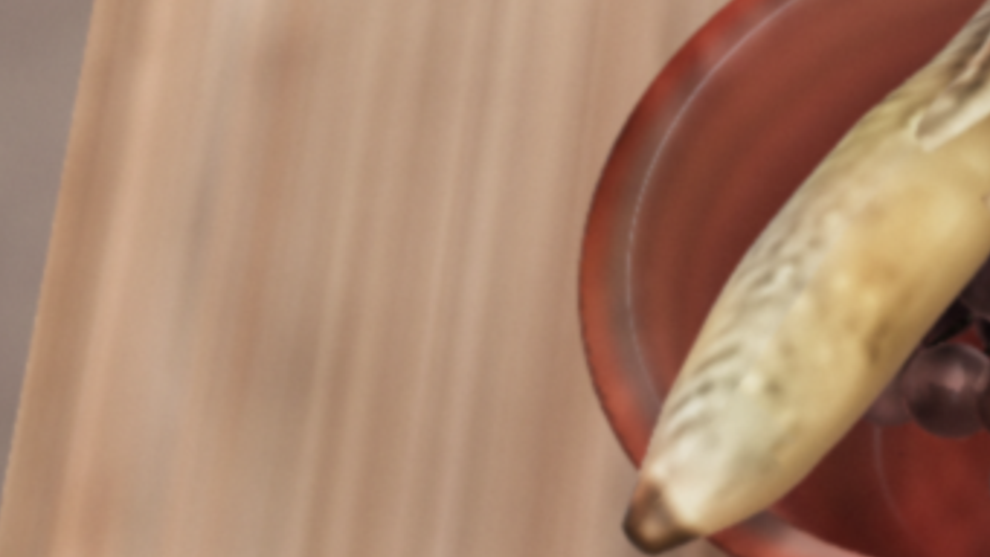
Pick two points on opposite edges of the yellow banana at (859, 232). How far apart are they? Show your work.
Actual span ≈ 3.4 cm
Edges: (804, 181), (943, 310)
Span in the image = √((943 - 804)² + (310 - 181)²) = 190 px
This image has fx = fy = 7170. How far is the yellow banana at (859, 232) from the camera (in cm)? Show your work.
Depth = focal length × actual span / span in the image = 7170 × 3.4 / 190 = 128.3 cm
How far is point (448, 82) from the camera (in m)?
1.40
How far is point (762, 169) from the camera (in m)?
1.31
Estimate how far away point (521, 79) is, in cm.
139.4
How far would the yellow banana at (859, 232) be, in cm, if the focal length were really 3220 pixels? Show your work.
Depth = focal length × actual span / span in the image = 3220 × 3.4 / 190 = 57.6 cm
